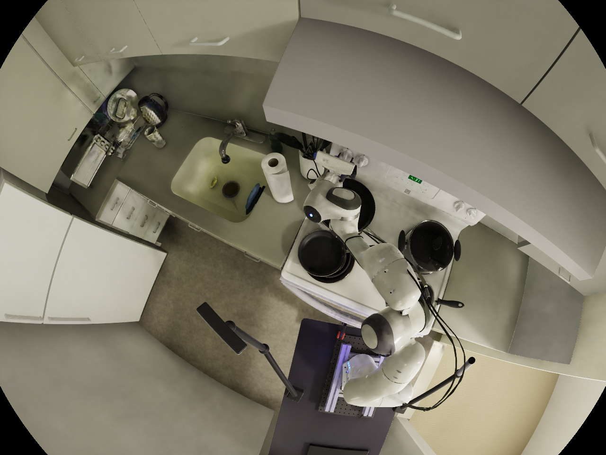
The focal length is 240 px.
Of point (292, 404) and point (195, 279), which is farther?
point (195, 279)

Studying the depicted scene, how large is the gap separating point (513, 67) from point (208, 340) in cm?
230.8

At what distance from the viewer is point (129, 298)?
61.31 inches

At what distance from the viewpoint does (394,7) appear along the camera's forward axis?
198 millimetres

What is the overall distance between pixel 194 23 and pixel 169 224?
212.1cm

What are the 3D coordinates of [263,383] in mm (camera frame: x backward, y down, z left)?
(-1674, 1314, 330)

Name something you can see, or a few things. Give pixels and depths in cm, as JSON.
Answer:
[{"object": "cookware", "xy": [425, 234], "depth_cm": 90.7}, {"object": "black frying pan", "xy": [324, 253], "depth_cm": 103.1}, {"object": "silver toaster oven", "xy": [81, 167], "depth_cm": 105.7}, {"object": "white paper towel roll", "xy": [271, 163], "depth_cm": 88.8}]

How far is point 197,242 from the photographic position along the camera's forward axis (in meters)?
2.034

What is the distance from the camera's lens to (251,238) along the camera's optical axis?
1.076 metres

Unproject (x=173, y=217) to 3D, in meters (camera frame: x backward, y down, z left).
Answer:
(-2.117, -0.102, 1.297)

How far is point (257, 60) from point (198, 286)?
6.000 feet

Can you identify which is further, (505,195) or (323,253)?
(323,253)

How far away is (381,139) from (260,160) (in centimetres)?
107.6

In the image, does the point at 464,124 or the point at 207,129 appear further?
the point at 207,129

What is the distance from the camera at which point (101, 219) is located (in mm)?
1229

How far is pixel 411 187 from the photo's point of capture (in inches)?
36.43

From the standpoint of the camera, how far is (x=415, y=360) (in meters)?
0.487

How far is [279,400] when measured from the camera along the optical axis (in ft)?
5.327
